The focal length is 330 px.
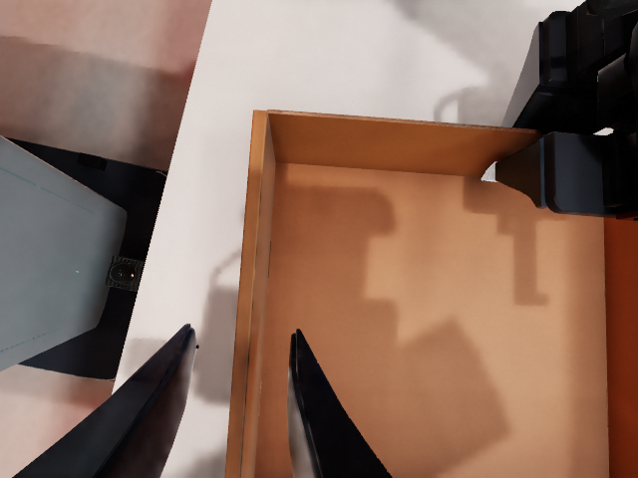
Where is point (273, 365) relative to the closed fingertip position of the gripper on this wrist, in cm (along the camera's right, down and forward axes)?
(0.0, 3.4, 6.9)

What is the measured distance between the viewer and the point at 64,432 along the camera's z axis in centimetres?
83.4

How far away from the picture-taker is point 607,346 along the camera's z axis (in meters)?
0.193

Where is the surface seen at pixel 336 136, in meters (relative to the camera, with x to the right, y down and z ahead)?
(0.007, -0.045, 0.146)

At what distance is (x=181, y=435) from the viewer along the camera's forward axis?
0.175 meters

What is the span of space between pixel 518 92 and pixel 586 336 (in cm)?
14.5

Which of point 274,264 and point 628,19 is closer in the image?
point 628,19

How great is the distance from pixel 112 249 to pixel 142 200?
0.134 metres

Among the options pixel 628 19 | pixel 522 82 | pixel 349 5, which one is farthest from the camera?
pixel 349 5

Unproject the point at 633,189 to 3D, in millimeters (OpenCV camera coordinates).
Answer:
(98, -15, 107)

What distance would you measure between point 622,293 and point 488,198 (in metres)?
0.086

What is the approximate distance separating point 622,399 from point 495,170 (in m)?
0.142

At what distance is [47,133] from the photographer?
0.906 m

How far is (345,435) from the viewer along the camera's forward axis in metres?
0.070

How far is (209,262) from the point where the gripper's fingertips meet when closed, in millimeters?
92

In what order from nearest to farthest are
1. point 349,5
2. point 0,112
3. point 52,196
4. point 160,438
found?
1. point 160,438
2. point 349,5
3. point 52,196
4. point 0,112

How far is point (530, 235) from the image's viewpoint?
194 millimetres

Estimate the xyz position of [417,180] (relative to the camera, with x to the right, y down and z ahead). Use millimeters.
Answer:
(56, -33, 190)

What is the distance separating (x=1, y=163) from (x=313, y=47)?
0.473 meters

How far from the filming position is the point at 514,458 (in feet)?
0.598

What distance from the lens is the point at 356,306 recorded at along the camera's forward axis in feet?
0.592

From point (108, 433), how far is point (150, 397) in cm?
1.0

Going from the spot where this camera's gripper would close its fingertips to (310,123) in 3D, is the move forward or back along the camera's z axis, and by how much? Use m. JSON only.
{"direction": "forward", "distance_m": 0.029}

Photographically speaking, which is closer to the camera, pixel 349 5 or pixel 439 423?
pixel 439 423

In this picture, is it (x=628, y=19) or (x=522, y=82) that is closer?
(x=628, y=19)

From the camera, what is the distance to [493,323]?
18.8 centimetres

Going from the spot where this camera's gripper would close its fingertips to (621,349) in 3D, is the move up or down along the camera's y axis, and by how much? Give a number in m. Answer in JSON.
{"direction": "down", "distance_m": 0.026}
